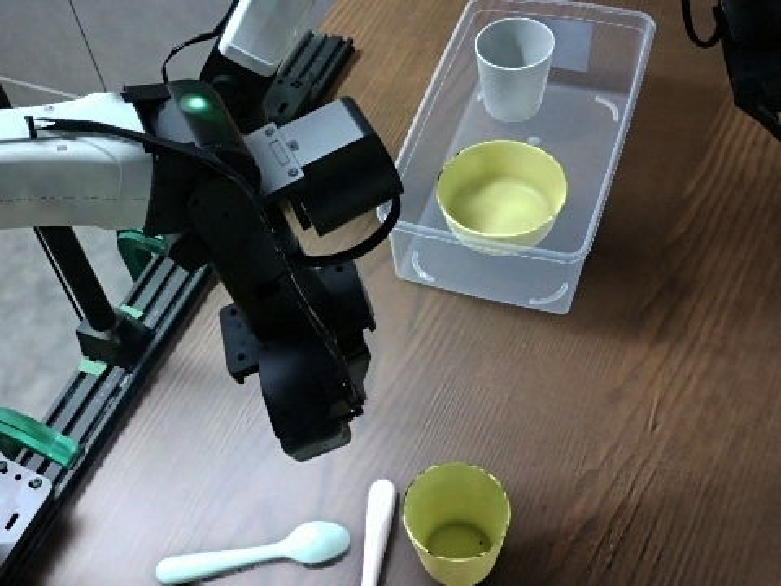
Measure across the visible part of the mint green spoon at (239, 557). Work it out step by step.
Actual span ~ 15.9 cm
Endpoints: (156, 574), (349, 535)
Span in pixels = sqrt((349 - 156)**2 + (574 - 535)**2) = 197 px
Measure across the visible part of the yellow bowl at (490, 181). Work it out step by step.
Actual span ~ 11.8 cm
Endpoints: (437, 178), (564, 203)
Span in pixels = sqrt((564 - 437)**2 + (203 - 178)**2) = 129 px
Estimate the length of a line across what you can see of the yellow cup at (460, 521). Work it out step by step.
Actual span ~ 8.9 cm
Endpoints: (432, 465), (487, 574)
Span in pixels = sqrt((487 - 432)**2 + (574 - 465)**2) = 122 px
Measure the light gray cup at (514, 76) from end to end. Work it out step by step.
Actual span ~ 10.3 cm
Endpoints: (514, 18), (514, 122)
Span in pixels = 122 - 18 = 104 px
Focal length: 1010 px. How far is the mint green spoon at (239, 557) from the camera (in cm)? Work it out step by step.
Distance = focal length * actual span / span in pixels = 1010 * 15.9 / 197 = 81.5 cm
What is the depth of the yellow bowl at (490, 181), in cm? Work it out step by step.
Distance = focal length * actual span / span in pixels = 1010 * 11.8 / 129 = 92.4 cm
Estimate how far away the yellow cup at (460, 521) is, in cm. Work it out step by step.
Distance = focal length * actual span / span in pixels = 1010 * 8.9 / 122 = 73.7 cm
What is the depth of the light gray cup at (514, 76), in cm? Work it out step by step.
Distance = focal length * actual span / span in pixels = 1010 * 10.3 / 104 = 100.0 cm
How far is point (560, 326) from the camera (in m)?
0.898
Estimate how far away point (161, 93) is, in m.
0.558
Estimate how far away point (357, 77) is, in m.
1.134
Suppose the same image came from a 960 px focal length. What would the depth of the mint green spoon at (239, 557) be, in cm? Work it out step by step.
Distance = focal length * actual span / span in pixels = 960 * 15.9 / 197 = 77.5 cm
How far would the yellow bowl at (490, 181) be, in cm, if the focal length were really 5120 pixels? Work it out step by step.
Distance = focal length * actual span / span in pixels = 5120 * 11.8 / 129 = 468.3 cm
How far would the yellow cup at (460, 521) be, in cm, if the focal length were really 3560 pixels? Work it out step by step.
Distance = focal length * actual span / span in pixels = 3560 * 8.9 / 122 = 259.7 cm
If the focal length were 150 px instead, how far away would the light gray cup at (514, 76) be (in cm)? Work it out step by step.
Distance = focal length * actual span / span in pixels = 150 * 10.3 / 104 = 14.9 cm
